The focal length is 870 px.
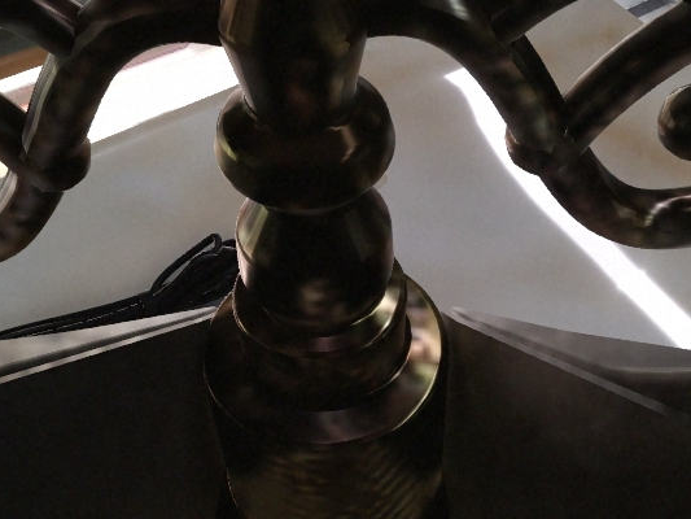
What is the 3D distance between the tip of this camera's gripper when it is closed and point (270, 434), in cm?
2.8

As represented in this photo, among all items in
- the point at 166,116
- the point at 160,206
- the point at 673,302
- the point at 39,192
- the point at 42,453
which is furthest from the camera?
the point at 166,116

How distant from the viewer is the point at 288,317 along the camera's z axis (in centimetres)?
7.5

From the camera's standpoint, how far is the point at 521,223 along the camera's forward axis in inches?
13.36

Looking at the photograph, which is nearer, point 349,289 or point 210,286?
point 349,289

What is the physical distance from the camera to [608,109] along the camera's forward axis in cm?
6.5

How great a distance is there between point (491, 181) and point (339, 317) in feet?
0.953

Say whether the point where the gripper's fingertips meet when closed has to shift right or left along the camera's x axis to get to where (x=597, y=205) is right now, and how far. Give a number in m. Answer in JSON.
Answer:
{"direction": "right", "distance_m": 0.023}

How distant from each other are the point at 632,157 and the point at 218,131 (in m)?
0.321

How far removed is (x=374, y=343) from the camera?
78 millimetres

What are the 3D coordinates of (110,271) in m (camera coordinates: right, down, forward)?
(-0.091, 0.005, 0.340)

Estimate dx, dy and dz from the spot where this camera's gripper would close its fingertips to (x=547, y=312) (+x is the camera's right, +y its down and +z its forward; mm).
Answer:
(75, 9, 202)

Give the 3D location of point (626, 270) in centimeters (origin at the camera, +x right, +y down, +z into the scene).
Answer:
(10.4, 0.4, 32.0)

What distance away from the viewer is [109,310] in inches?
12.27

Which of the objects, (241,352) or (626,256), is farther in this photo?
(626,256)

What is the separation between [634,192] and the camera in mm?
75

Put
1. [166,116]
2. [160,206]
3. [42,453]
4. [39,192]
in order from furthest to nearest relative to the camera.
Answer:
[166,116] → [160,206] → [39,192] → [42,453]

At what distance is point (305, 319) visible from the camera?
75mm

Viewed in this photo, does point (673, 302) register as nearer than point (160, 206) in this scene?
Yes

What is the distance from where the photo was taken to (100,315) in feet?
1.019

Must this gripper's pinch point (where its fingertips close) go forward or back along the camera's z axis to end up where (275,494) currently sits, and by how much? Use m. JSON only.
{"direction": "back", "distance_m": 0.019}

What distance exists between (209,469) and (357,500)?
0.016 m

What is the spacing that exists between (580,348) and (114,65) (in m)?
0.037

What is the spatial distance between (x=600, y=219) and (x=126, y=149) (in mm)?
337

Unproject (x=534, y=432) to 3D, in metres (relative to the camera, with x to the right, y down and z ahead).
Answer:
(0.012, 0.011, 0.055)

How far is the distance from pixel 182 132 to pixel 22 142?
32.8 cm

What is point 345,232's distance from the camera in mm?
70
